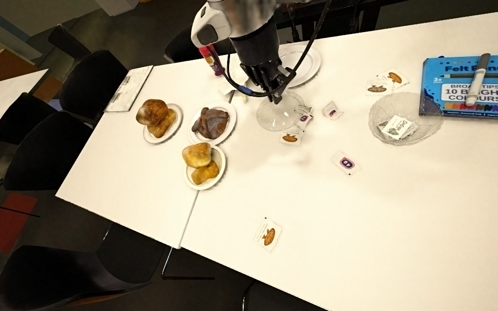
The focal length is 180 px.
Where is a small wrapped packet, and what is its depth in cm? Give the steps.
Pixel: (340, 162)
Endpoints: (335, 154), (355, 171)
Apparent size = √((355 - 335)² + (171 - 154)²) = 26 px
True size ≈ 5.9 cm
Depth = focal length · true size / apparent size = 180 · 5.9 / 26 = 40.8 cm
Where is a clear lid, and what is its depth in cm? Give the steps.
Pixel: (296, 108)
Endpoints: (256, 120), (304, 104)
Apparent size = √((304 - 256)² + (120 - 104)²) = 51 px
True size ≈ 12.3 cm
Depth = focal length · true size / apparent size = 180 · 12.3 / 51 = 43.4 cm
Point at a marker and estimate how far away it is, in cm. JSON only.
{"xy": [478, 81], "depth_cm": 36.9}
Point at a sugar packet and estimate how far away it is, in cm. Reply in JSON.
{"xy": [395, 129], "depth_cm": 40.2}
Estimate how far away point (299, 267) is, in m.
0.373
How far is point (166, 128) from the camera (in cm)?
67.8
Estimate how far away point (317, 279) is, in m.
0.355
